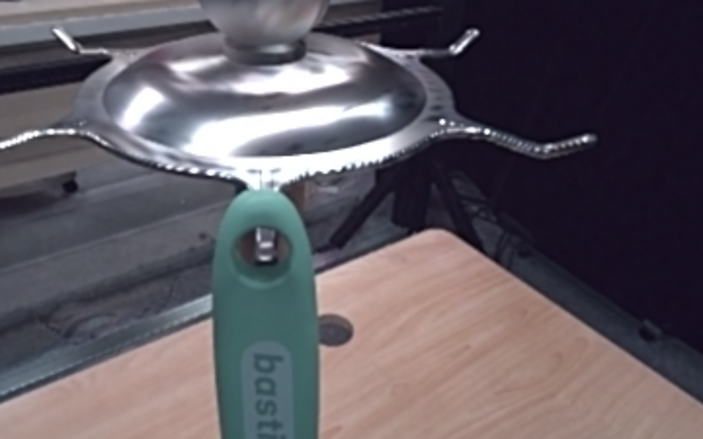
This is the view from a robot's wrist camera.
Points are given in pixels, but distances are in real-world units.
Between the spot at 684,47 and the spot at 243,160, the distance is 151cm.
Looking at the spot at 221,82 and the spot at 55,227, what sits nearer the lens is the spot at 221,82.
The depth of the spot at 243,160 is 9cm.
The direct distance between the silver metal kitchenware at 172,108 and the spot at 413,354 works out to 51cm.
